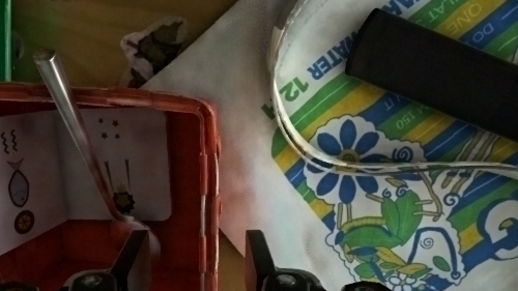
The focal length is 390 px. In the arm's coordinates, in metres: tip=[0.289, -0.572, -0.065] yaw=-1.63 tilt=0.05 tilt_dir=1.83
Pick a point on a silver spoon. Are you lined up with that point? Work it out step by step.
Silver spoon: pixel (116, 229)
Where the gripper would land: (200, 240)
Gap right in the picture ≈ -0.059 m
Gap up in the picture ≈ -0.028 m, ignoring height (the point only appears above the landing spot because of the viewpoint)
Picture right, in the arm's axes = (cos(yaw), sin(yaw)) = (cos(-1.63), sin(-1.63)) = (-0.059, -0.998)
Picture up, in the arm's axes = (-sin(yaw), cos(yaw)) = (0.998, -0.059)
Move = gap right × picture right + gap up × picture up = -0.059 × (-0.059, -0.998) + (-0.028) × (0.998, -0.059) = (-0.024, 0.061) m
New position = tip + move = (0.289, -0.572) + (-0.024, 0.061) = (0.265, -0.511) m
Length of the move = √((-0.024)² + 0.061²) = 0.066 m
Lined up (within 0.02 m)? 0.066 ≥ 0.02, so no
